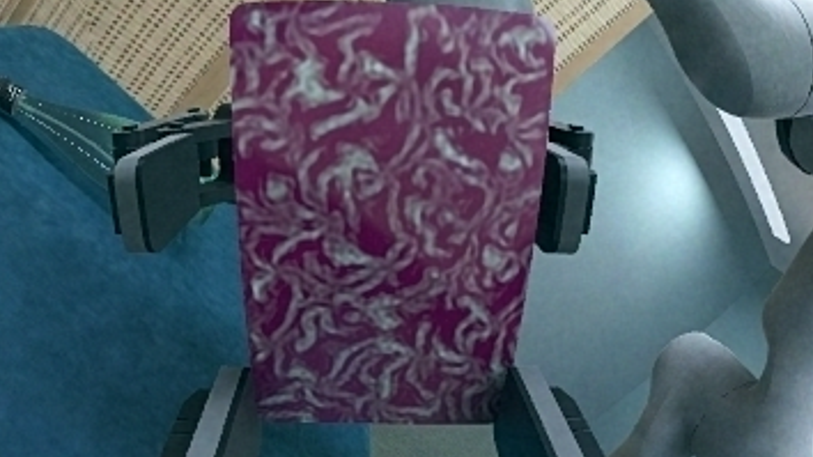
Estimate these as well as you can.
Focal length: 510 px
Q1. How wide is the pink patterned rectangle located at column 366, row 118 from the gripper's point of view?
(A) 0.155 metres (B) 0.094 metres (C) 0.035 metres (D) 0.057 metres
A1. (D) 0.057 metres

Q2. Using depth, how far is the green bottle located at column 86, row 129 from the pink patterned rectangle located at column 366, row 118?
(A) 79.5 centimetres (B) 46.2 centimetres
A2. (B) 46.2 centimetres

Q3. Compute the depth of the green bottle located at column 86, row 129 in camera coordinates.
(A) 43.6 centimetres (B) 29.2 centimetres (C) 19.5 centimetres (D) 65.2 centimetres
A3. (A) 43.6 centimetres

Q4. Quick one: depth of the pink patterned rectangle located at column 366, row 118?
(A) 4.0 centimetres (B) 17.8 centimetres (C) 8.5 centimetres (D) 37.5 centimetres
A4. (C) 8.5 centimetres

